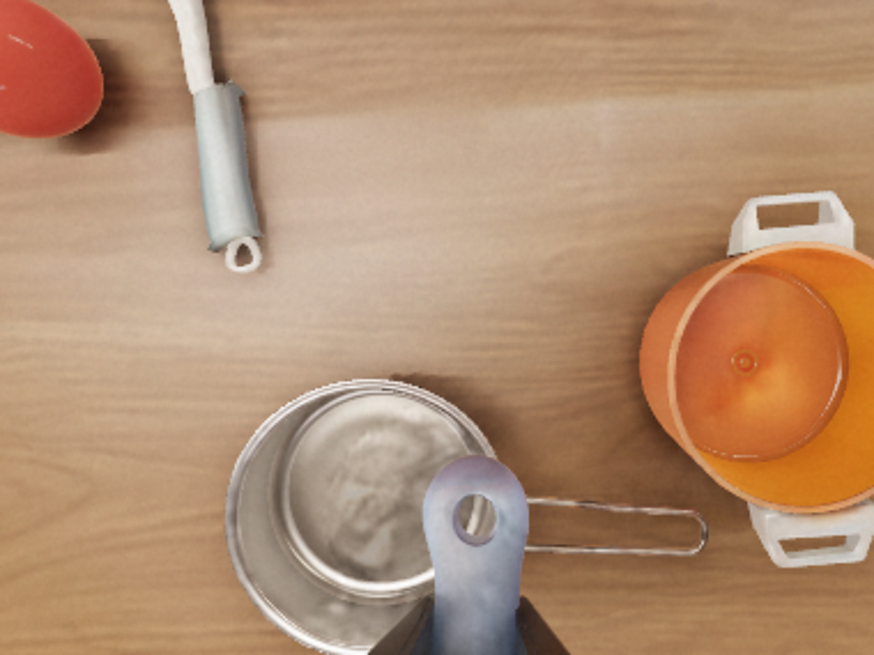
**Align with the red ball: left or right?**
left

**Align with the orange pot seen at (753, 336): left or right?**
right

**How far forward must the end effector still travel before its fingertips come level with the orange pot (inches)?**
3.8

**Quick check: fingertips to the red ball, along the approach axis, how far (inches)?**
4.1

